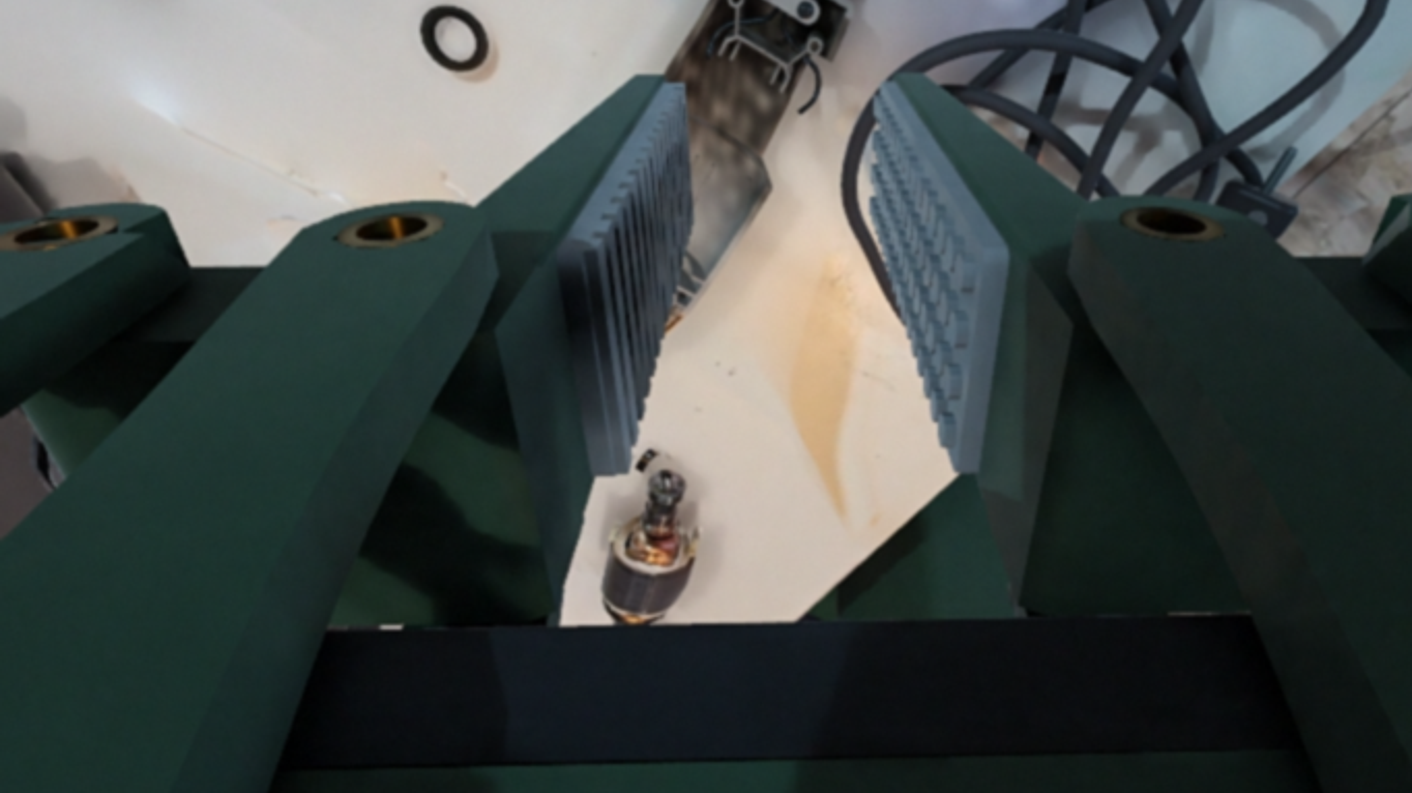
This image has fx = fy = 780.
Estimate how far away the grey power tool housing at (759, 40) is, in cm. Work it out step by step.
Real size ≈ 4.0 cm
Edge pixels: (702, 12), (817, 68)
Apparent size = √((817 − 702)² + (68 − 12)²) = 128 px
Distance = focal length × real size / apparent size = 780 × 4.0 / 128 = 24.4 cm
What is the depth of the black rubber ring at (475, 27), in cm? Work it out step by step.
Real size ≈ 2.3 cm
Edge pixels: (422, 39), (488, 39)
Apparent size = 488 − 422 = 66 px
Distance = focal length × real size / apparent size = 780 × 2.3 / 66 = 27.2 cm
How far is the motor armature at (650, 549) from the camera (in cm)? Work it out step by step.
Real size ≈ 4.2 cm
Edge pixels: (608, 538), (693, 561)
Apparent size = √((693 − 608)² + (561 − 538)²) = 88 px
Distance = focal length × real size / apparent size = 780 × 4.2 / 88 = 37.2 cm
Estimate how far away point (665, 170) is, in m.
0.095
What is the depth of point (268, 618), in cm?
2.2
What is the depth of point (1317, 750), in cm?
2.2
